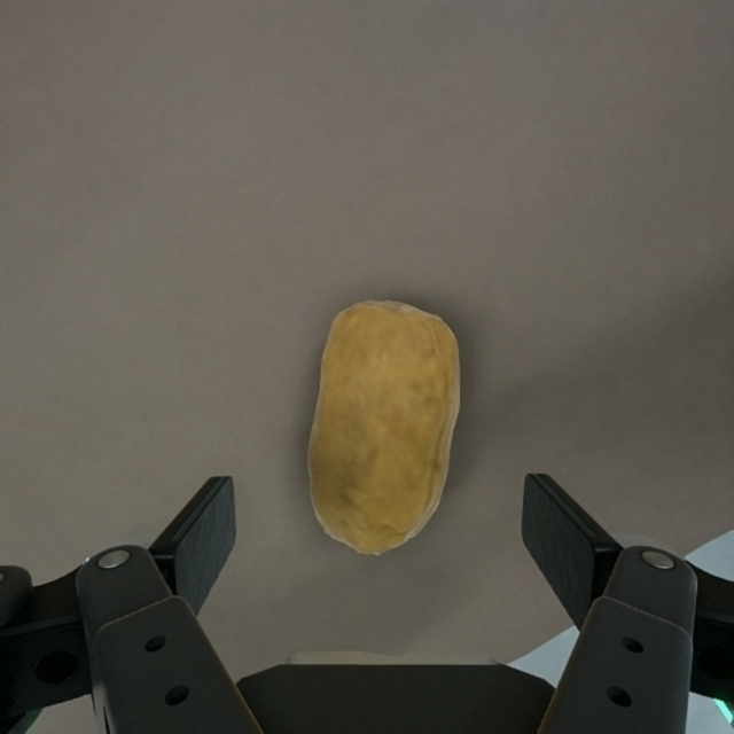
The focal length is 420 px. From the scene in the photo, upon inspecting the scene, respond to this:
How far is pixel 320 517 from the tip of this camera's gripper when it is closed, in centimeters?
2.1

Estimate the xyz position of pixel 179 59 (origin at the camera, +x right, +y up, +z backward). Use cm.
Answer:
(-5.6, 9.2, -12.5)

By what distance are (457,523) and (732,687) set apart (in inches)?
4.34

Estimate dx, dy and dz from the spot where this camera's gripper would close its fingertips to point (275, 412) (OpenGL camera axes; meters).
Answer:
(-0.039, 0.021, -0.026)

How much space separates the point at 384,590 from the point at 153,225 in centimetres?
17.4

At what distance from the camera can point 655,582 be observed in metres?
0.070

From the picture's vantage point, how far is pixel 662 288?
146 mm

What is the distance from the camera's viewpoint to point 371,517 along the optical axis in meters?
0.125

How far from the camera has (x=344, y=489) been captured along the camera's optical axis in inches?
4.91

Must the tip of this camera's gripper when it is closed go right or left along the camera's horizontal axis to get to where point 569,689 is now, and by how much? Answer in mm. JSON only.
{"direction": "right", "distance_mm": 19}

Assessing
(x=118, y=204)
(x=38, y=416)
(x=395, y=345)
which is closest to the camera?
(x=395, y=345)

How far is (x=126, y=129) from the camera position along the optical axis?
131mm

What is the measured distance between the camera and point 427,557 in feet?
0.596

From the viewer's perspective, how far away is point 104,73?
0.414 ft

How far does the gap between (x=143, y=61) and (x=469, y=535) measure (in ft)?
0.671

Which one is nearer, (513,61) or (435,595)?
(513,61)

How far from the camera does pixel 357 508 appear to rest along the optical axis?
0.406 ft

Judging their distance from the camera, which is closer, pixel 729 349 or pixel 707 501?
pixel 729 349

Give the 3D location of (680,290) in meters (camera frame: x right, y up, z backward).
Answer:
(0.110, 0.027, -0.146)

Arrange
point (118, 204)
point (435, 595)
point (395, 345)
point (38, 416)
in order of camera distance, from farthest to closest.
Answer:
point (435, 595)
point (38, 416)
point (118, 204)
point (395, 345)

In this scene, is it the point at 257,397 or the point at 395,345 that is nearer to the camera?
the point at 395,345

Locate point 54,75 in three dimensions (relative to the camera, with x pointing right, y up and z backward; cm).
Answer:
(-9.5, 8.8, -12.6)

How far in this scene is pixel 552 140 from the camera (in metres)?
0.132

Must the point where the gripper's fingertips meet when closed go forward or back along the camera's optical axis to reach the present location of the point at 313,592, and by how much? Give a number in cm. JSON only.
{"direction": "forward", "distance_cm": 5.3}

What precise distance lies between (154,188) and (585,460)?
18.6cm

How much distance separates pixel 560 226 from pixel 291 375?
0.107 meters

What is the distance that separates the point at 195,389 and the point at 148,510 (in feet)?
0.198
